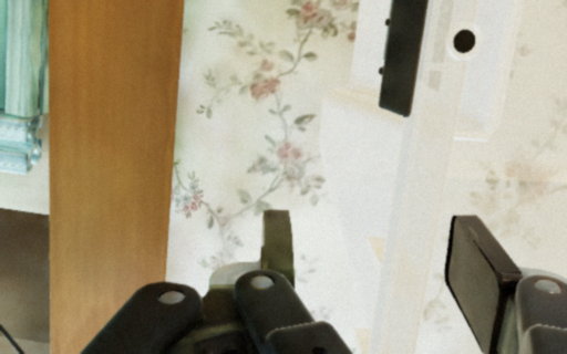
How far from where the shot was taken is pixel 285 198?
44.6cm

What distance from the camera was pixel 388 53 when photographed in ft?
0.385

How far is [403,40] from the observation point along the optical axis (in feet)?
0.373

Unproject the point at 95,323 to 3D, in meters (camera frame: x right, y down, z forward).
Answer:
(-0.111, 0.087, 0.356)

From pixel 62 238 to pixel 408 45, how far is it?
27.3 cm

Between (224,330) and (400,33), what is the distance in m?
0.067

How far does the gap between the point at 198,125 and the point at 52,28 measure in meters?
0.165

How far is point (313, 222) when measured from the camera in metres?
0.448

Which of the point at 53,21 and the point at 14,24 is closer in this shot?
the point at 53,21

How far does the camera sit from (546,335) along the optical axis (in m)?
0.104

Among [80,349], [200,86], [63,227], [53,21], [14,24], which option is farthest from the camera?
[200,86]

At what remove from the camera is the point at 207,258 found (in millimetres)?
476

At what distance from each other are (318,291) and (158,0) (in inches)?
10.27

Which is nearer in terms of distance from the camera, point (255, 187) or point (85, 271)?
point (85, 271)

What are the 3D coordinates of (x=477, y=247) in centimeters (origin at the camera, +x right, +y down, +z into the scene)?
(4.9, 1.8, 15.3)

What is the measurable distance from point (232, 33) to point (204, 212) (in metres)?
0.138

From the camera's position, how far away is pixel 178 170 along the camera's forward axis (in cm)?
47.0

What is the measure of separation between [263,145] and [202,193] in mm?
63

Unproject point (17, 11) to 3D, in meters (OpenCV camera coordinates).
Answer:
(-0.170, -0.106, 0.384)

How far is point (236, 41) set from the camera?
0.425m

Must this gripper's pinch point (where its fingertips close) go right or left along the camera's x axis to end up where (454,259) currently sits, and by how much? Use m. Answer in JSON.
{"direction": "right", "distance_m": 0.025}

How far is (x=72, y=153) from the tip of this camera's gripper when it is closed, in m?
0.201

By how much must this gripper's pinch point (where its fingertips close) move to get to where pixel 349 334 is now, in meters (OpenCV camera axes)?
(0.028, 0.107, 0.303)

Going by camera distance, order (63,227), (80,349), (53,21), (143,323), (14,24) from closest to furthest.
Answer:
(143,323) → (53,21) → (63,227) → (80,349) → (14,24)

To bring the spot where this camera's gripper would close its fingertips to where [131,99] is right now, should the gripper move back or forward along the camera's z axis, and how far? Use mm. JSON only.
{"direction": "forward", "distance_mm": 136}

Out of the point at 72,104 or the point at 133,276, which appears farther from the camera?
the point at 133,276

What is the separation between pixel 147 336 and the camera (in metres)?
0.107
